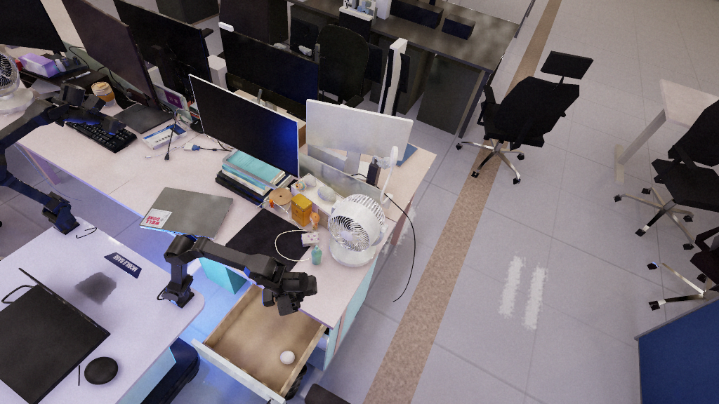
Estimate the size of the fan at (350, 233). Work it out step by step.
Actual span ≈ 30.1 cm
Endpoints: (336, 260), (371, 198)
Span in the image = √((371 − 336)² + (260 − 198)²) = 71 px
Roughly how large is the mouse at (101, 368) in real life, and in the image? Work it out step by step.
Actual span ≈ 8.1 cm
Endpoints: (101, 357), (101, 384)
Span in the image = 384 − 357 = 27 px
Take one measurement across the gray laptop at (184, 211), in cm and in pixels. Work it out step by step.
Actual span ≈ 32.3 cm
Endpoints: (151, 206), (224, 219)
Span in the image = √((224 − 151)² + (219 − 206)²) = 74 px
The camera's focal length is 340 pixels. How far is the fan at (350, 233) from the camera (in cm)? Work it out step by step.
Distance from the camera = focal length × actual span ÷ span in the image = 340 × 30.1 ÷ 71 = 144.1 cm
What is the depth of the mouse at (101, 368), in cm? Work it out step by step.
Distance from the camera = focal length × actual span ÷ span in the image = 340 × 8.1 ÷ 27 = 102.0 cm
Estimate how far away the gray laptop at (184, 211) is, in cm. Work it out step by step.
Distance from the camera = focal length × actual span ÷ span in the image = 340 × 32.3 ÷ 74 = 148.4 cm
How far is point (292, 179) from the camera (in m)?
1.74
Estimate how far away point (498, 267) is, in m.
2.44
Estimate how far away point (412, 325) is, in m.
2.09
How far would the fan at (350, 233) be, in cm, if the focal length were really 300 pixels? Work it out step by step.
Distance from the camera = focal length × actual span ÷ span in the image = 300 × 30.1 ÷ 71 = 127.2 cm
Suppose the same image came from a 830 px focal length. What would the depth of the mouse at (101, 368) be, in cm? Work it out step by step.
Distance from the camera = focal length × actual span ÷ span in the image = 830 × 8.1 ÷ 27 = 249.0 cm
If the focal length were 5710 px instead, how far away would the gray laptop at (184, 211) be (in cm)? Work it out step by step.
Distance from the camera = focal length × actual span ÷ span in the image = 5710 × 32.3 ÷ 74 = 2492.3 cm
